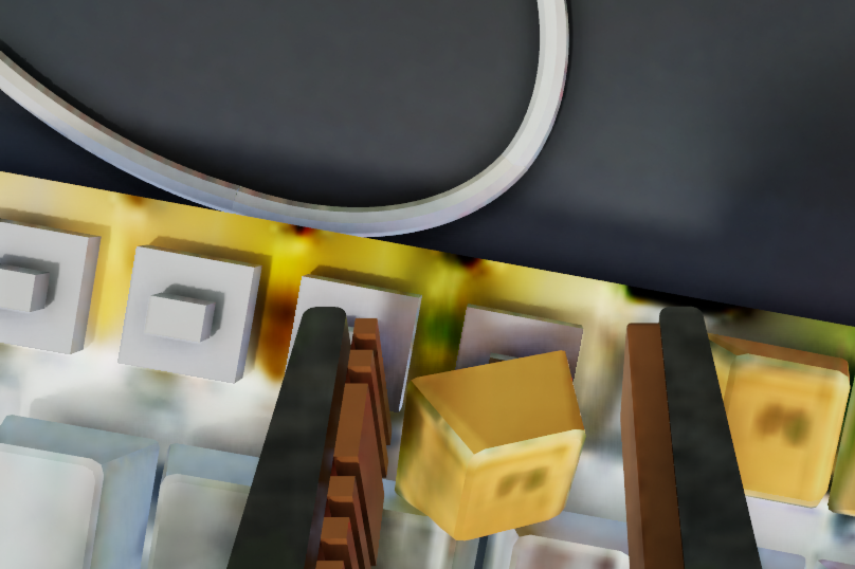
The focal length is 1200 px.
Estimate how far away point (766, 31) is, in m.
0.159
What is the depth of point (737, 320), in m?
0.136
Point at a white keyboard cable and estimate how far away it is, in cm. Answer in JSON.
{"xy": [202, 195], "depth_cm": 15.2}
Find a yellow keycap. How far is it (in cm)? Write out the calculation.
Position in the image: (483, 472)
Opposite edges: (472, 367), (503, 530)
Span in the image = √((503 − 472)² + (530 − 367)²) = 166 px
True span ≈ 1.7 cm
Distance from the camera = focal length × true span / span in the image = 1200 × 1.7 / 166 = 12.3 cm
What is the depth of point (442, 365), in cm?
13.6
